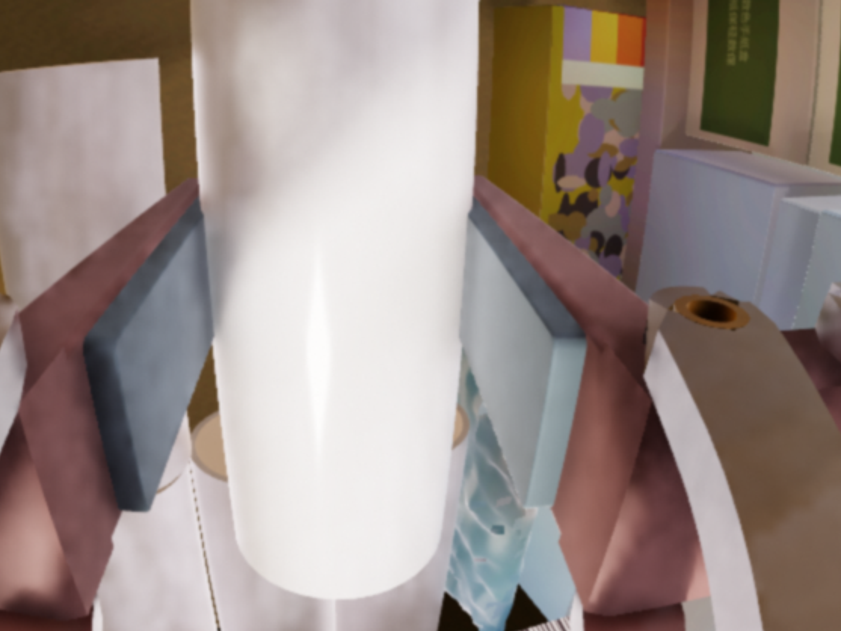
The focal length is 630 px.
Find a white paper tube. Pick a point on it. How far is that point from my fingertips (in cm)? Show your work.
Where the fingertips would meet: pixel (335, 236), depth ≈ 10.9 cm
White paper tube: pixel (325, 184), depth ≈ 7.3 cm
Ahead = object depth - fingertip depth = 7.3 - 10.9 = -3.6 cm
Right of the fingertips ≈ -0.2 cm
Down from the fingertips ≈ -0.5 cm
Total distance = √(ahead² + right² + down²) = √((-3.6)² + (-0.2)² + (-0.5)²) = 3.6 cm
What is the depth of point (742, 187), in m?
0.122
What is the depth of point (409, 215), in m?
0.076
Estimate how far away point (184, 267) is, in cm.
7.6
